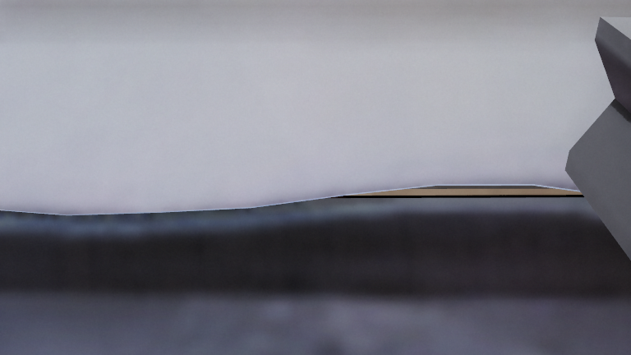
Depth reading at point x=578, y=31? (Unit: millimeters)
173mm
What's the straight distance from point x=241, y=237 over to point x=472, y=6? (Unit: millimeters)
80mm
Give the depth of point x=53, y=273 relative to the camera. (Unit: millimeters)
174mm
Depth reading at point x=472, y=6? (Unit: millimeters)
175mm
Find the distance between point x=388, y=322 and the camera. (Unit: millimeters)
168mm
